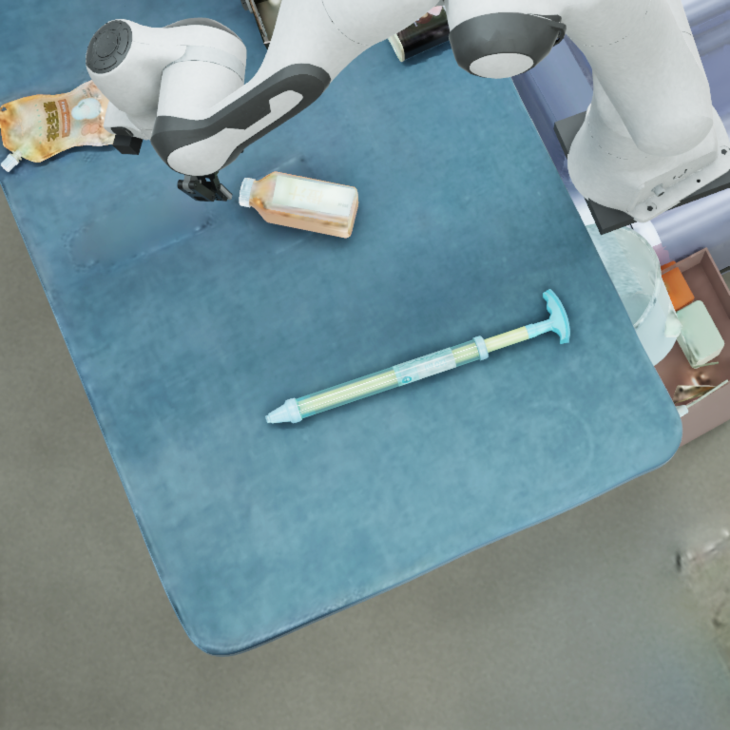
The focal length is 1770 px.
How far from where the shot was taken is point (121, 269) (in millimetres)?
2432

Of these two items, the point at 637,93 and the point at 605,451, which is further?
the point at 605,451

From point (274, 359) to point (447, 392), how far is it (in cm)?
23.8

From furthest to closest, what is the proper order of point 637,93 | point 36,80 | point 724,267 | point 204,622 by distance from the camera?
point 724,267 > point 36,80 > point 204,622 > point 637,93

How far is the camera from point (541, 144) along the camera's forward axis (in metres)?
2.46

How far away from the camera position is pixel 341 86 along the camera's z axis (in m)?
2.50

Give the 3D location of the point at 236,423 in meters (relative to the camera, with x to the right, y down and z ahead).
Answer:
(-0.173, 0.078, 2.366)

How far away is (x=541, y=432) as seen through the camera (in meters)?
2.35

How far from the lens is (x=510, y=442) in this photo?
7.700ft

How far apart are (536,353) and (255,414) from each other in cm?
38.8

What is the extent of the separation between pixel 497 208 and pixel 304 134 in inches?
11.48

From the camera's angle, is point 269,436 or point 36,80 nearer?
point 269,436

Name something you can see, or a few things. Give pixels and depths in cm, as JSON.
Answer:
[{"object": "orange bottle", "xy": [302, 194], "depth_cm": 238.9}, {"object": "yellow cyan tube", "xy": [399, 371], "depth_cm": 234.8}]

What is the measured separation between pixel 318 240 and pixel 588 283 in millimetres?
374

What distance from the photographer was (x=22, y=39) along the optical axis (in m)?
2.54

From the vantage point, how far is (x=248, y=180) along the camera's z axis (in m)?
2.42

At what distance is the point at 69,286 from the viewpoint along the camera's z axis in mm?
2428

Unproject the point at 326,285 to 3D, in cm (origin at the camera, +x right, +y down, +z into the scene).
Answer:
(-5.3, -10.9, 241.6)
